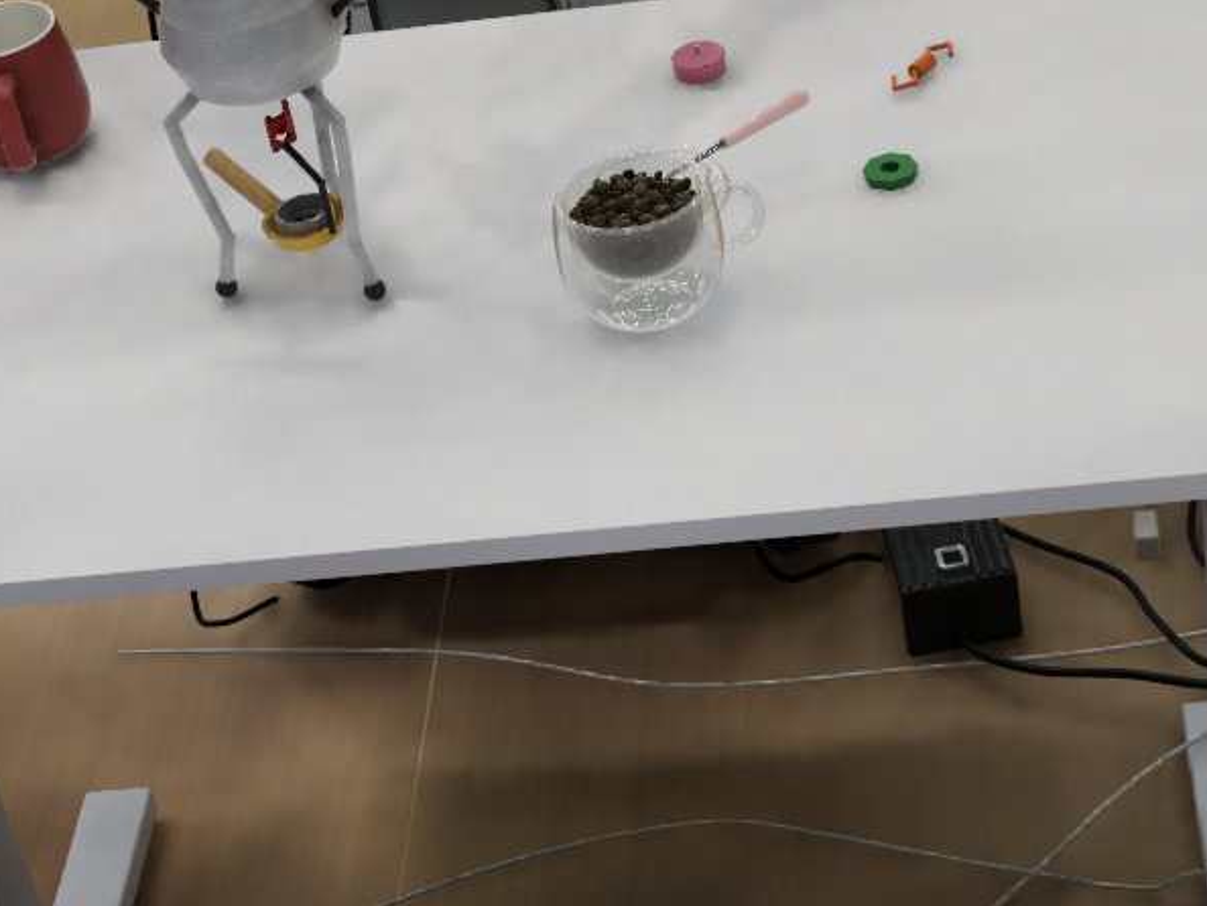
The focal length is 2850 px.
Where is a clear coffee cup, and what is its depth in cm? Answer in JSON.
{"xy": [685, 263], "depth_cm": 162.5}
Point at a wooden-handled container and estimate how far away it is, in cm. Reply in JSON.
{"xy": [328, 234], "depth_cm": 173.6}
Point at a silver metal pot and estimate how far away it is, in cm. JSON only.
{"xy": [265, 43], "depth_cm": 162.7}
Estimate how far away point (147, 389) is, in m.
1.702
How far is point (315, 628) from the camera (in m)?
2.680
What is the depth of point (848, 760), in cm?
242.7
